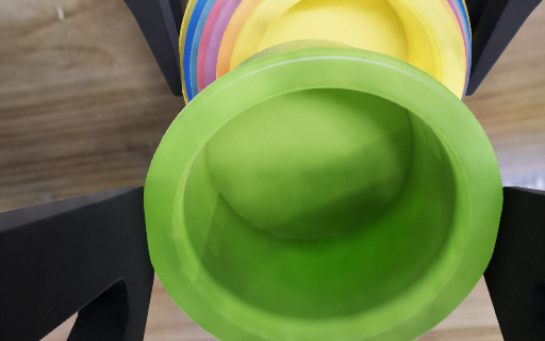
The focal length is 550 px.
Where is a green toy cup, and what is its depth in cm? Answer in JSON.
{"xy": [360, 180], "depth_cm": 10.4}
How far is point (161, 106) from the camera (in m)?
0.213
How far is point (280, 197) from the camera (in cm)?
10.6
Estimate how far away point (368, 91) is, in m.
0.068
